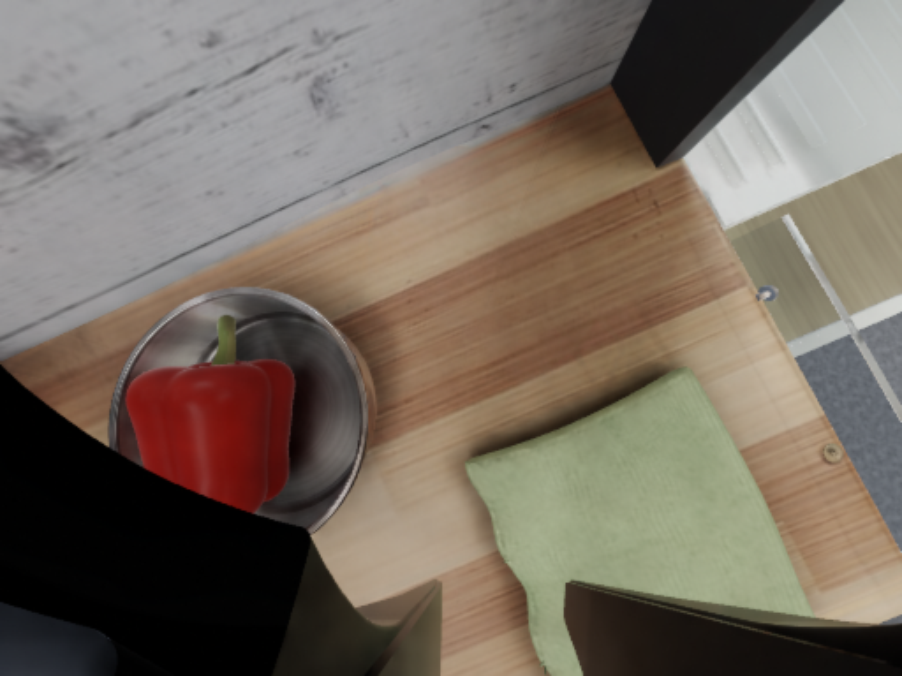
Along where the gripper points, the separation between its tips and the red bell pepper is 2.1 centimetres.
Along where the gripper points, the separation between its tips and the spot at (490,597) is 3.9 centimetres.
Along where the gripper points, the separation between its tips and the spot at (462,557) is 4.3 centimetres.
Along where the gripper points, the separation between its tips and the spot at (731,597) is 2.5 centimetres.
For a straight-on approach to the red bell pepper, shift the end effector 8.4 centimetres to the left and 3.4 centimetres up.
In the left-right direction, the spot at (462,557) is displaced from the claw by 1.0 centimetres to the left.
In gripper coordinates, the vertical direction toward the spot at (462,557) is down.
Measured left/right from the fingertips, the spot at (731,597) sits 8.9 centimetres to the right.
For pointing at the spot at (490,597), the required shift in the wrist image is down.
